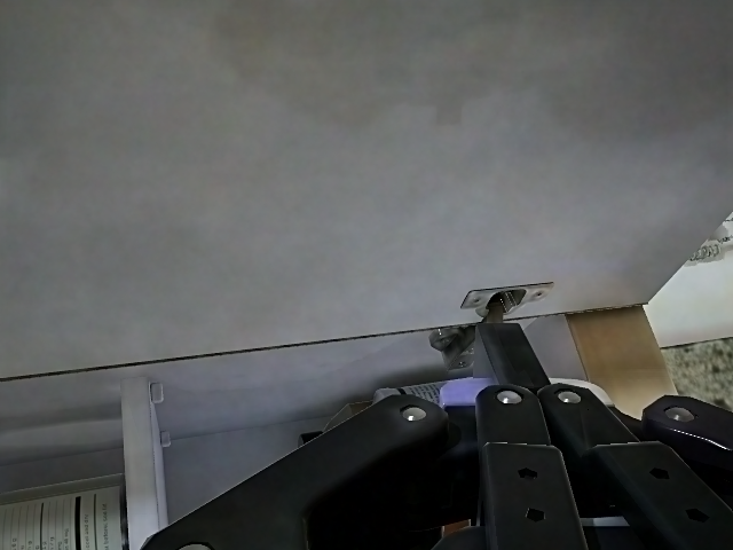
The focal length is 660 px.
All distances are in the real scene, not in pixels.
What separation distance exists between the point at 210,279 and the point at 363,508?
23.9cm

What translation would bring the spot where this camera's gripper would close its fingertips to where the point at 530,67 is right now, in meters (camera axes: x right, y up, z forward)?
(0.035, 0.107, 0.104)

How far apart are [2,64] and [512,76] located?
19.0cm

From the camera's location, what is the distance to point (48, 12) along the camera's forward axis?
0.207 m

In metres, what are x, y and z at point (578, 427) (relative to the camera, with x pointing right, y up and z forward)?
(0.036, -0.026, 0.113)

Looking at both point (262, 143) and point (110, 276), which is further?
point (110, 276)

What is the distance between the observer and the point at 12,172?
254 mm

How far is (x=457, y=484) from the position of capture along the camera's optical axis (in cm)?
11.9

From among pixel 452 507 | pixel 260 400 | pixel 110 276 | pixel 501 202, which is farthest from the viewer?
pixel 260 400

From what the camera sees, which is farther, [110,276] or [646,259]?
[646,259]

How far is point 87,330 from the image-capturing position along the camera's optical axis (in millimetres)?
351

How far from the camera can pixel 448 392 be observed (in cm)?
13.7

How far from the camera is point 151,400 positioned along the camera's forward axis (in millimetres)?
465

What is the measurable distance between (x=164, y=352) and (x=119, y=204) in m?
0.130

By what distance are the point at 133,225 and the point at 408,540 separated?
218 mm

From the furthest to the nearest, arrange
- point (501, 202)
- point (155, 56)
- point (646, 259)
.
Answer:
point (646, 259)
point (501, 202)
point (155, 56)

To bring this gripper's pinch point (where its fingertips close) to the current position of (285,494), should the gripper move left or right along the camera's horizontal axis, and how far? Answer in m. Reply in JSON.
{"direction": "left", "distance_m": 0.045}

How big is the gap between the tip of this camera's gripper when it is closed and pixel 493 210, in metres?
0.191

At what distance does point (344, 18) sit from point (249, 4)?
0.112 feet

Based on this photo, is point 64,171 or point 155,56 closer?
point 155,56

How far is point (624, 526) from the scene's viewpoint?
0.095 m

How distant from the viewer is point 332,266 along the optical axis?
357 mm

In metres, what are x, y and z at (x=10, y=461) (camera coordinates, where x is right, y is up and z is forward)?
(-0.314, -0.164, 0.584)

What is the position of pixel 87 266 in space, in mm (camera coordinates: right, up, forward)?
(-130, 4, 309)

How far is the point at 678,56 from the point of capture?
0.290 m

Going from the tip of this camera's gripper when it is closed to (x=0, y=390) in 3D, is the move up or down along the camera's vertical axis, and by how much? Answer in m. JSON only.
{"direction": "down", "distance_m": 0.052}

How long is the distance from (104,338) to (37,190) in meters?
0.118
